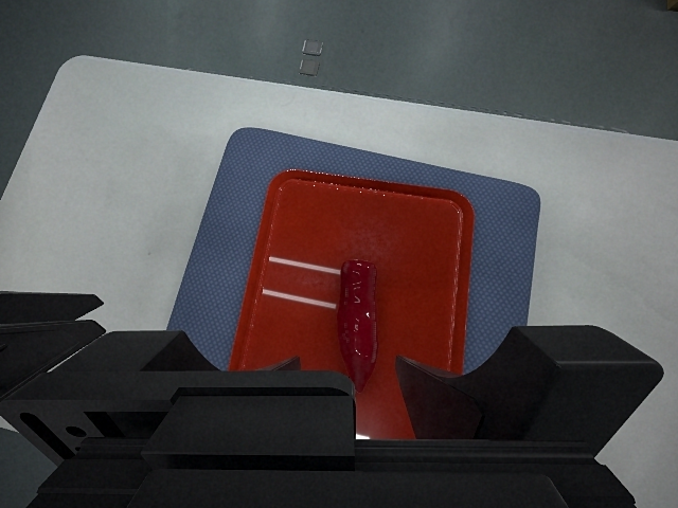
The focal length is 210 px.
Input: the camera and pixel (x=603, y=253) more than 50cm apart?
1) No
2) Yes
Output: 1) No
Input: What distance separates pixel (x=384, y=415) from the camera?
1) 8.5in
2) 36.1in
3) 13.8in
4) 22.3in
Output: 1) 8.5in
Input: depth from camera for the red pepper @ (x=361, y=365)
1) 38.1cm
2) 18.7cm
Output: 2) 18.7cm
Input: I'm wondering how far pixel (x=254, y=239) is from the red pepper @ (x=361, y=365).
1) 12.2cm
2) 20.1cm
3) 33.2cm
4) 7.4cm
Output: 2) 20.1cm
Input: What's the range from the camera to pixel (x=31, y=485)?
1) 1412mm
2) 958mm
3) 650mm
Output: 2) 958mm
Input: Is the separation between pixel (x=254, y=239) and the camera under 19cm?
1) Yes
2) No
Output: 2) No
